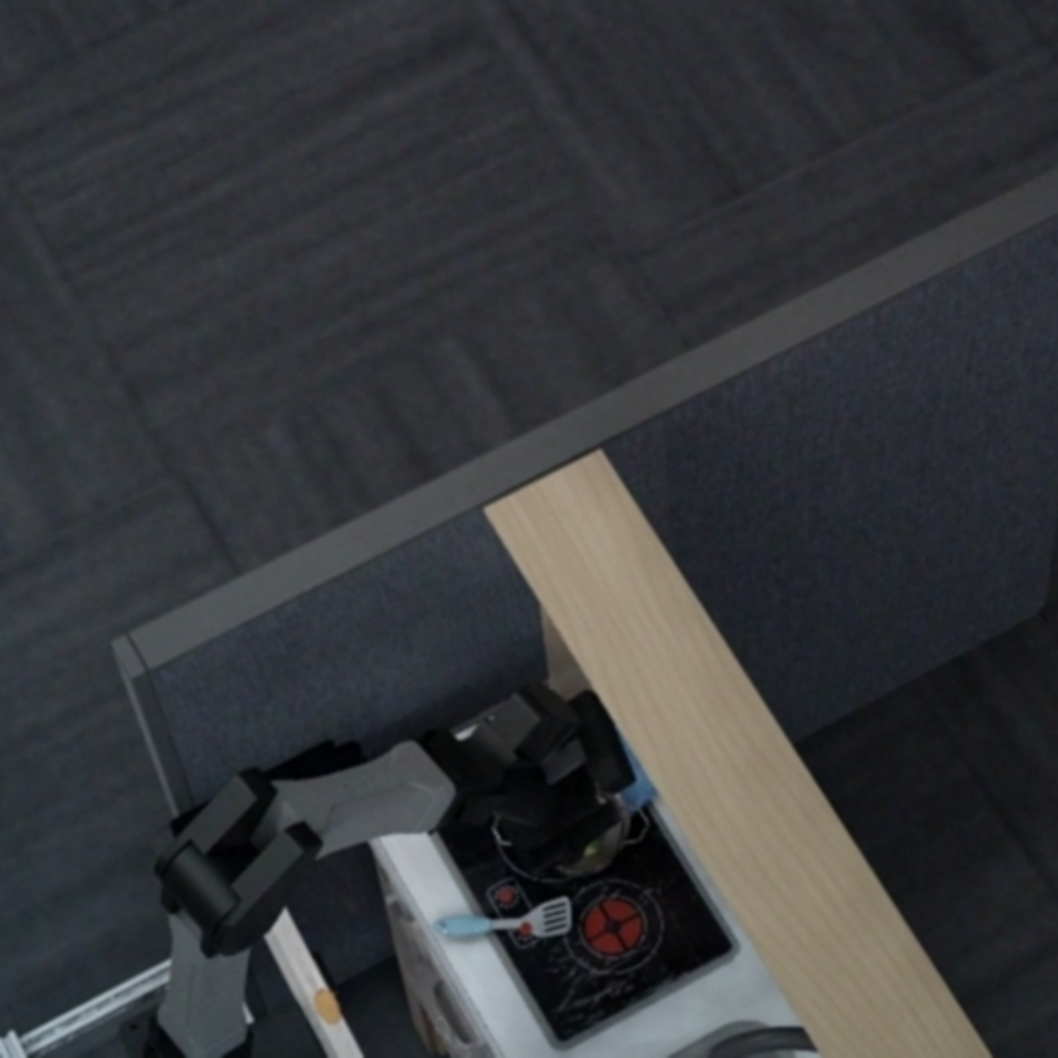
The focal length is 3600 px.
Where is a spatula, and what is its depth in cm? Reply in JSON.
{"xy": [456, 922], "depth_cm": 329.4}
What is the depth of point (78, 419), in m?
4.314
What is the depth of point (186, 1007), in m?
3.014
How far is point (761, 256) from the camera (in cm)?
439.7
